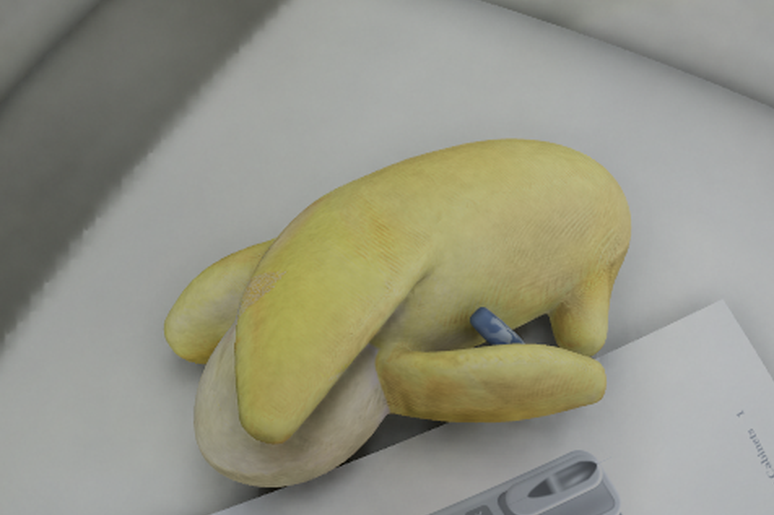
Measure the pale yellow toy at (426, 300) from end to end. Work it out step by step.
True size ≈ 11.3 cm
Edge pixels: (195, 363), (628, 246)
Apparent size = √((628 − 195)² + (363 − 246)²) = 449 px
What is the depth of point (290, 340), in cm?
13.8
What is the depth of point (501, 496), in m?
0.181
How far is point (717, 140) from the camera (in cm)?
24.4
